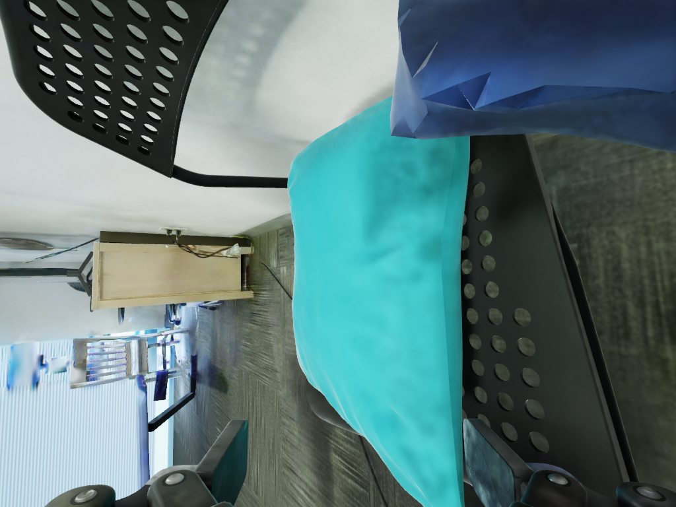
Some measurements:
am i right that the surface at (499,199) is further from camera than the dark flat panel at (9,276)
Reply YES or NO. NO
Give an estimate of the distance between the dark flat panel at (9,276) and the teal cushion at (398,239). Answer in inches. 75.3 inches
Guess how far the teal cushion at (398,239) is from the lens. Answer in inches. 8.6 inches
Any idea how far the surface at (168,39) is from the surface at (301,98)? Answer in inches. 10.4 inches
What's the depth to the surface at (180,300)? Answer in inches. 63.1 inches
what is distance of the surface at (473,213) to the camera
Answer in inches. 11.0 inches
How far from the camera would you say the surface at (179,210) is? Answer in inches. 45.7 inches
